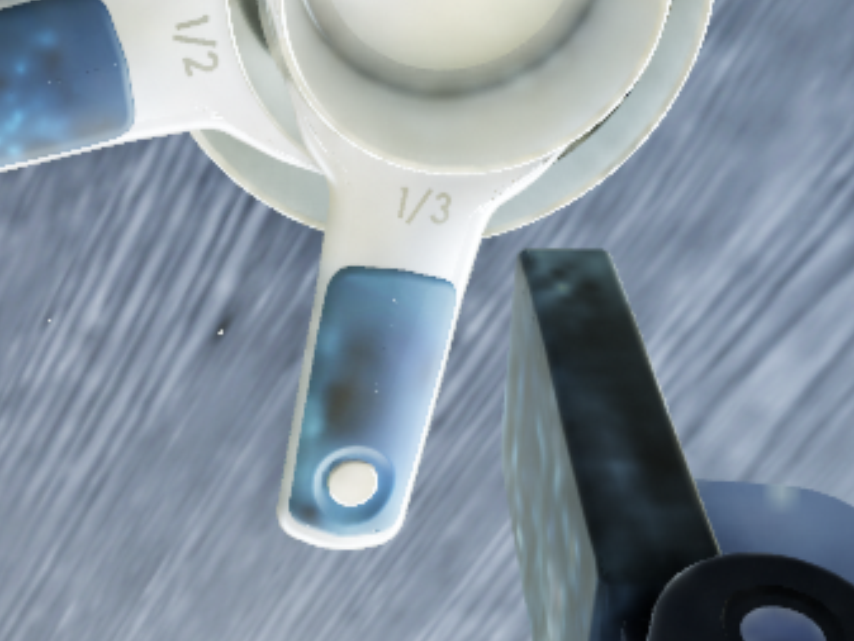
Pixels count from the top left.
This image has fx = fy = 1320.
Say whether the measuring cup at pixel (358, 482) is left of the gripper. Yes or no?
No
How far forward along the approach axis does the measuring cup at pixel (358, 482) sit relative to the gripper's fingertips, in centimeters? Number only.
8.8
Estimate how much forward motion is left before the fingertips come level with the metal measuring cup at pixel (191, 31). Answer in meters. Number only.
0.099
